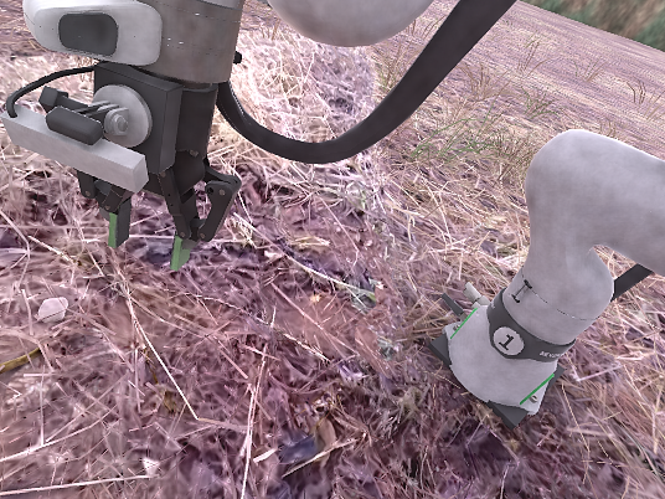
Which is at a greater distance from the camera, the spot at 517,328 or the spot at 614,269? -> The spot at 614,269.
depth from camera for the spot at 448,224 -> 103.5 centimetres.
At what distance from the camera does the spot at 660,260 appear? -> 47.0 centimetres.
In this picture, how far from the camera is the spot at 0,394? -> 40.3 centimetres.
